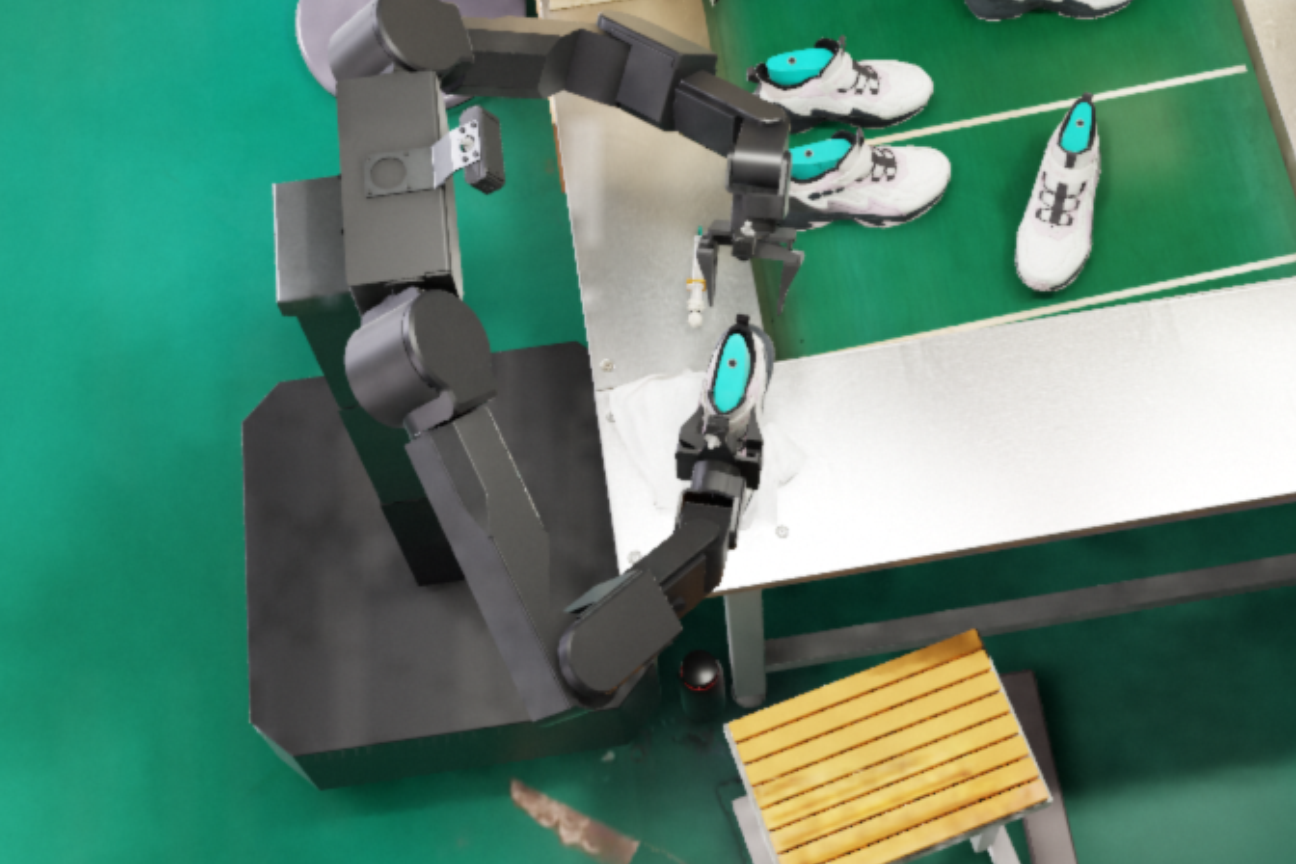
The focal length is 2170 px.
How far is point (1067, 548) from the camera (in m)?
3.593
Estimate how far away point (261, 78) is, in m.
4.080
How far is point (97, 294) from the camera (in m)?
3.862
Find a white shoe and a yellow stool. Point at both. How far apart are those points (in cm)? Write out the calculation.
White shoe: at (1065, 216), depth: about 296.8 cm
Yellow stool: at (926, 758), depth: about 291.7 cm
Difference across the image: about 75.1 cm
Depth difference = 296.8 - 291.7 = 5.1 cm
Total distance = sqrt(difference across the image^2 + depth difference^2) = sqrt(75.1^2 + 5.1^2) = 75.3 cm
